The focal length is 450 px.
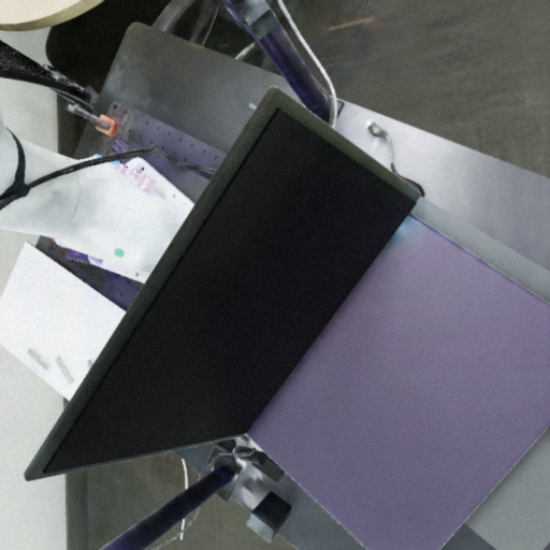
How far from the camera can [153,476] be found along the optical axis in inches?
64.57

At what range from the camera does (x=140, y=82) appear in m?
0.798

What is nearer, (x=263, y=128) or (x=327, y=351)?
(x=263, y=128)

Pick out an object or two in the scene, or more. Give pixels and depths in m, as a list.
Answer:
- purple-grey rectangular panel (362, 341): 0.507 m

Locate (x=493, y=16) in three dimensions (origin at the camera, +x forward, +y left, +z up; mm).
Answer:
(1290, -623, 736)

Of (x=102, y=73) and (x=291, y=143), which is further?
(x=102, y=73)

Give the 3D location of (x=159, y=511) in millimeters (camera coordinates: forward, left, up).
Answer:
(539, 138, -282)

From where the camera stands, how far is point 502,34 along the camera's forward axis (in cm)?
128.0

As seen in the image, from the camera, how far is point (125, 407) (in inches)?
14.72

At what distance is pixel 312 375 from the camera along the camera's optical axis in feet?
1.726

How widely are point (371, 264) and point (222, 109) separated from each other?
0.402 m

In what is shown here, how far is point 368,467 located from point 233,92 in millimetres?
583

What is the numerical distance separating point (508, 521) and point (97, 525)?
66.93 inches

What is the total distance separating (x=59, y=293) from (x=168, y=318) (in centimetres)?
58.1

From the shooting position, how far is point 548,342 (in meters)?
0.444

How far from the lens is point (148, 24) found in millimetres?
1155

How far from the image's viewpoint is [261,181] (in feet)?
1.071

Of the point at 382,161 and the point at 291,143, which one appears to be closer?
the point at 291,143
